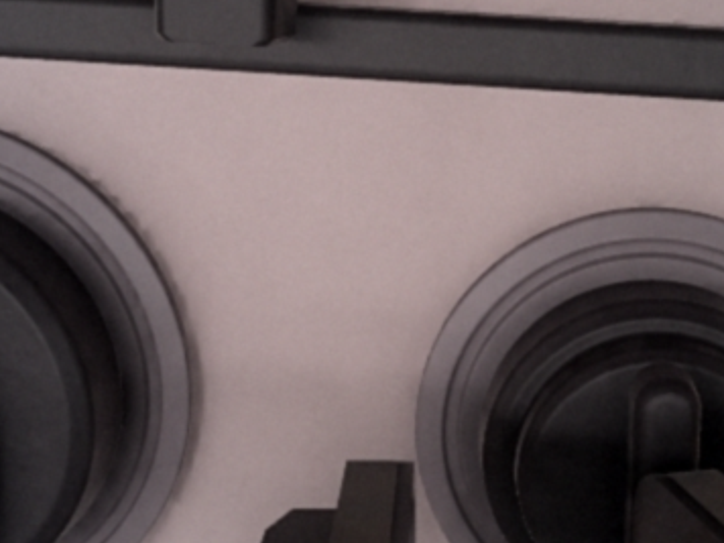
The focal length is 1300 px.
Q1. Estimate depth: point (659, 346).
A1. 13.2 cm.

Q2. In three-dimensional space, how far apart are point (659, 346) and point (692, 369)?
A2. My estimate is 0.4 cm.

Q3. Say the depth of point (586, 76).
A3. It's about 13.1 cm away.

